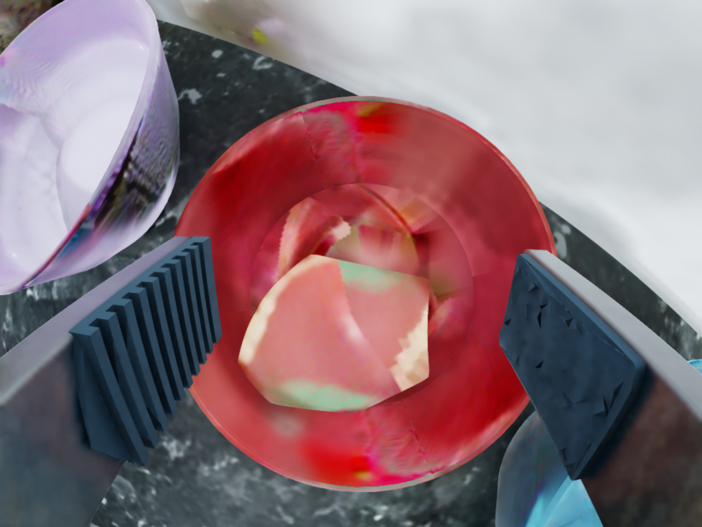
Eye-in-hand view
Judging by depth only, is the pinkish-red chunk @ x=313, y=351 nearer to the viewer than point x=184, y=244? True or false?

False

Judging by depth only, is point x=59, y=241 nearer to the viewer than point x=449, y=119? True or false?

False

Judging by depth only, is point x=3, y=149 nearer to the viewer than point x=539, y=497? True or false?

False

What is the depth value of point x=73, y=257? Answer in a sentence.

In this image, the depth of point x=73, y=257 is roughly 3.1 inches.

What's the depth to point x=136, y=121? Answer in a sentence.

Point x=136, y=121 lies at roughly 2.9 inches from the camera.

What is the distance between point x=136, y=121 and the pinkish-red chunk @ x=313, y=351, measured point to point? Answer in a sentence.

The Euclidean distance from point x=136, y=121 to the pinkish-red chunk @ x=313, y=351 measures 3.0 inches.

Find the real distance, not the image one, between point x=184, y=244 and point x=59, y=241. Answer in a sentence.

A string stretched from point x=184, y=244 to point x=59, y=241 would measure 4.2 inches.

